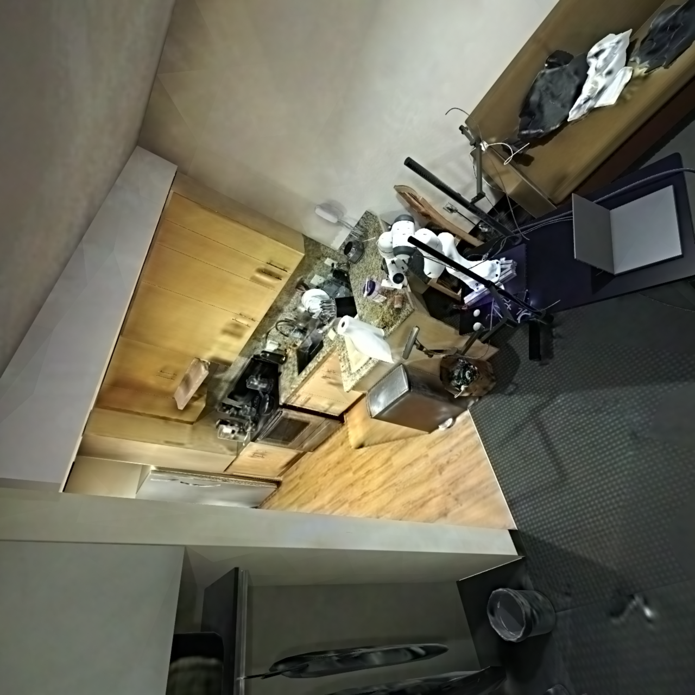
(1) How much farther off is the surface at (381, 358) than the laptop at (646, 223)?
(A) 1.00 metres
(B) 4.00 metres
(C) 2.52 metres
(D) 1.58 metres
Solution: (A) 1.00 metres
(2) Say the depth of the trash can at (426, 395).
(A) 2.84 metres
(B) 5.93 metres
(C) 0.65 metres
(D) 1.36 metres
Solution: (A) 2.84 metres
(3) Estimate the distance from the camera to the wooden chair at (435, 223).
(A) 3.13 metres
(B) 1.51 metres
Solution: (A) 3.13 metres
(4) I need to know which is nearer the camera, the surface at (322, 321) or the surface at (372, 268).
(A) the surface at (322, 321)
(B) the surface at (372, 268)
Solution: (B) the surface at (372, 268)
(5) Checking: how far is the surface at (638, 267) from my camera right now?
(A) 0.53 metres
(B) 1.61 metres
(C) 2.79 metres
(D) 0.93 metres
Solution: (B) 1.61 metres
